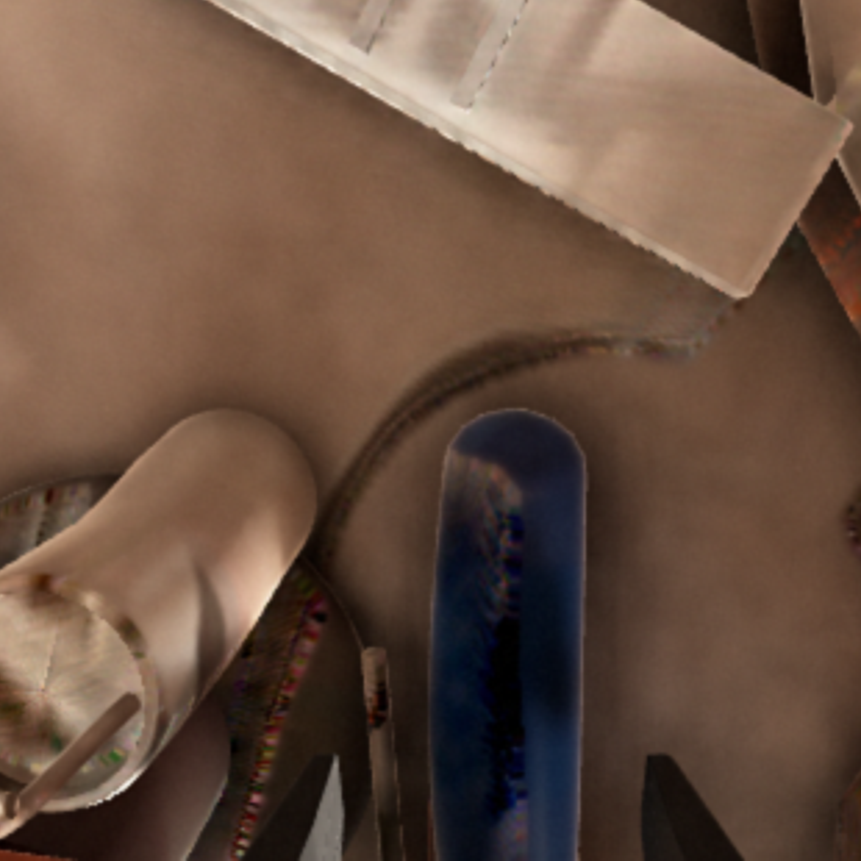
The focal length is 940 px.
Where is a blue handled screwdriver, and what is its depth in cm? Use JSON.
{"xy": [531, 515], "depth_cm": 12.8}
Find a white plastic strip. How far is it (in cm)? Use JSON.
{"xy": [595, 131], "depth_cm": 9.8}
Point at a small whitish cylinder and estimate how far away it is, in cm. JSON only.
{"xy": [98, 706], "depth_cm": 10.6}
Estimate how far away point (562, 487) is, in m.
0.13
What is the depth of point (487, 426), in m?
0.13
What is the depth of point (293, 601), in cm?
15.2
